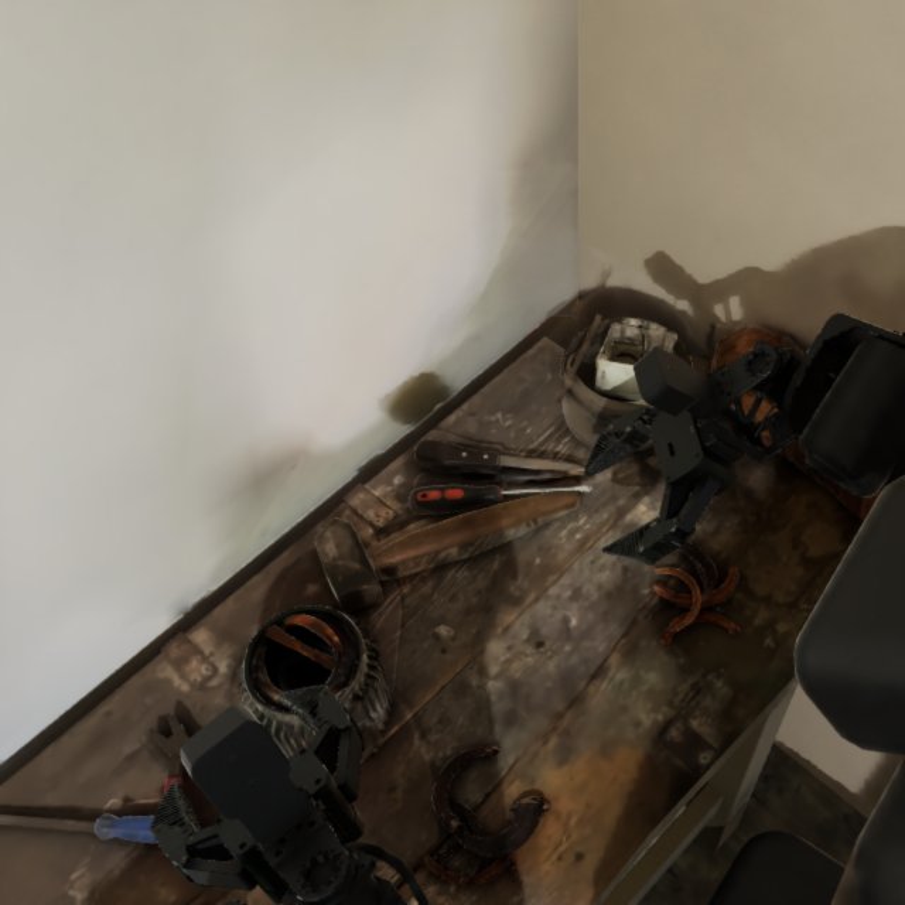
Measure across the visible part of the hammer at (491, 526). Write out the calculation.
True size ≈ 24.3 cm
Edges: (376, 565), (578, 498)
Size in pixels = √((578 − 376)² + (565 − 498)²) = 213 px
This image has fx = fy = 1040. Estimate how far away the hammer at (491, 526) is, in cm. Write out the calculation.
Distance from the camera = focal length × true size / size in pixels = 1040 × 24.3 / 213 = 118.6 cm
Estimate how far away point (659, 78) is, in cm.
114.2
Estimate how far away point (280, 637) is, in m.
1.024
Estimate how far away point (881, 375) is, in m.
0.825
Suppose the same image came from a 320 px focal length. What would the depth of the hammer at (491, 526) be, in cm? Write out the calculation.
Distance from the camera = focal length × true size / size in pixels = 320 × 24.3 / 213 = 36.5 cm
